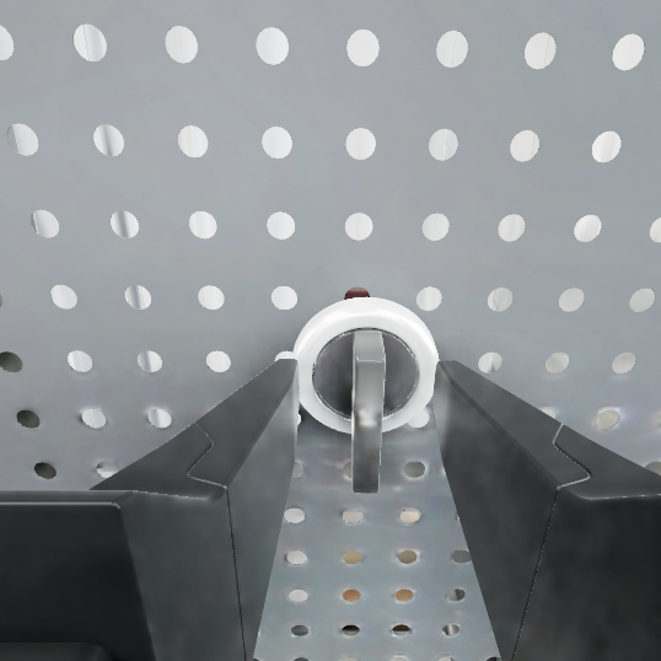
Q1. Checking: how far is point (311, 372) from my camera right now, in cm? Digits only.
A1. 11.7

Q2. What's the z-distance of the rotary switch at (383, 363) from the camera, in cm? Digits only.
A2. 10.1

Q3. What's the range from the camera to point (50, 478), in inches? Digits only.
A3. 5.6

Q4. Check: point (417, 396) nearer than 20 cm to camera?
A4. yes

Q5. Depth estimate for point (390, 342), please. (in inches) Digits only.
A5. 4.5

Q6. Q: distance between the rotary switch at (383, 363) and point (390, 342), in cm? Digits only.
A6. 1.4

